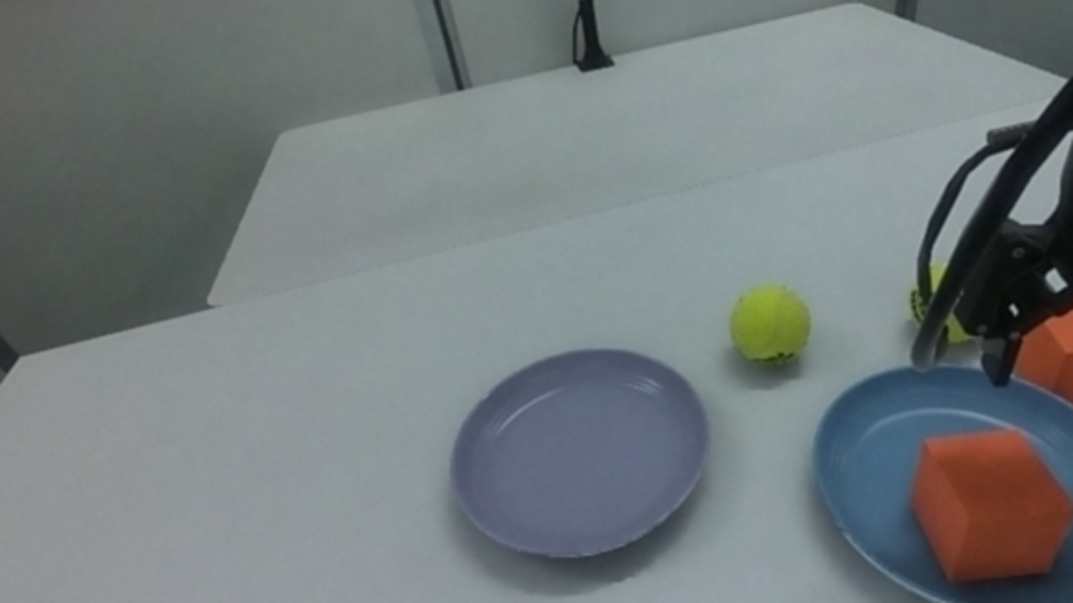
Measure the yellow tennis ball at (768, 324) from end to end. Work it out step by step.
Physical size ≈ 6.6 cm
Endpoints: (731, 316), (810, 334)
Size in pixels = √((810 − 731)² + (334 − 316)²) = 81 px
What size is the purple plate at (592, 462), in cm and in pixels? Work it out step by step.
Physical size ≈ 19.8 cm
Endpoints: (455, 494), (707, 410)
Size in pixels = √((707 − 455)² + (494 − 410)²) = 266 px
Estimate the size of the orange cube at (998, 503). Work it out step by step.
Physical size ≈ 9.0 cm
Endpoints: (916, 513), (1068, 496)
Size in pixels = √((1068 − 916)² + (513 − 496)²) = 153 px
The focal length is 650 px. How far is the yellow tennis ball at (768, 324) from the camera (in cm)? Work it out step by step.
Distance from the camera = focal length × physical size / size in pixels = 650 × 6.6 / 81 = 53.0 cm
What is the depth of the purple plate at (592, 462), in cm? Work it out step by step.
Distance from the camera = focal length × physical size / size in pixels = 650 × 19.8 / 266 = 48.4 cm
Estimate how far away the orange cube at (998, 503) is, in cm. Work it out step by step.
Distance from the camera = focal length × physical size / size in pixels = 650 × 9.0 / 153 = 38.2 cm
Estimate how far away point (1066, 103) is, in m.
0.102
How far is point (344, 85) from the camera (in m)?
1.225
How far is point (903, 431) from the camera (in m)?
0.492
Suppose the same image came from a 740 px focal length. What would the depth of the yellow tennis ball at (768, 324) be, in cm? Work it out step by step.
Distance from the camera = focal length × physical size / size in pixels = 740 × 6.6 / 81 = 60.3 cm
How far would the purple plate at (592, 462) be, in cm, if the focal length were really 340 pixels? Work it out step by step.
Distance from the camera = focal length × physical size / size in pixels = 340 × 19.8 / 266 = 25.3 cm
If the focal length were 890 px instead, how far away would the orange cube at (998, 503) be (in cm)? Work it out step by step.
Distance from the camera = focal length × physical size / size in pixels = 890 × 9.0 / 153 = 52.4 cm
